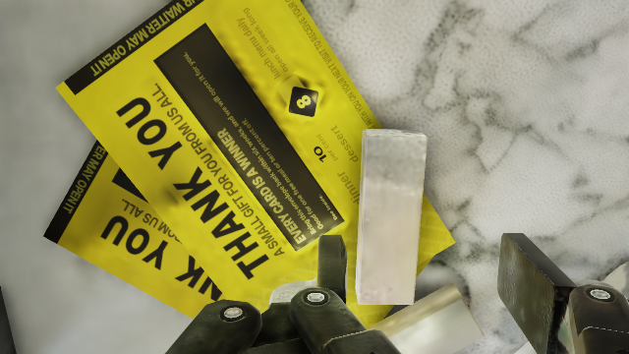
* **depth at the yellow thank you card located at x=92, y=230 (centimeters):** 23.7
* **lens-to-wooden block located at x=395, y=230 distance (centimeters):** 21.9
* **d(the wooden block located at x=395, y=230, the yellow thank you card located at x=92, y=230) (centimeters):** 13.5
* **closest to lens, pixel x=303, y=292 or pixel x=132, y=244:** pixel x=303, y=292
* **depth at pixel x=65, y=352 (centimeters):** 25.8
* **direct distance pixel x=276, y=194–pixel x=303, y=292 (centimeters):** 11.1
